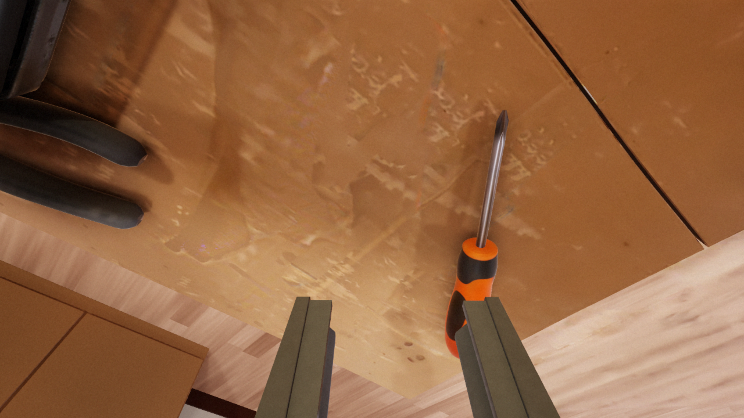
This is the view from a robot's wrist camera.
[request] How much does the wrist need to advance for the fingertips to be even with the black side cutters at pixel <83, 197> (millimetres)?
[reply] 64
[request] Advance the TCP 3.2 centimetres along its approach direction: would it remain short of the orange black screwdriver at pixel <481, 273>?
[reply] Yes
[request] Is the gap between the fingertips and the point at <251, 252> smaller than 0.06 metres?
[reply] No
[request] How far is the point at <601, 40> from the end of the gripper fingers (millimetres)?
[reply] 139
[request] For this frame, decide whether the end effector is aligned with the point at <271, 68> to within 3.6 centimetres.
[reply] No
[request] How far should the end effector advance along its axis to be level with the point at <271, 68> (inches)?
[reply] 3.0
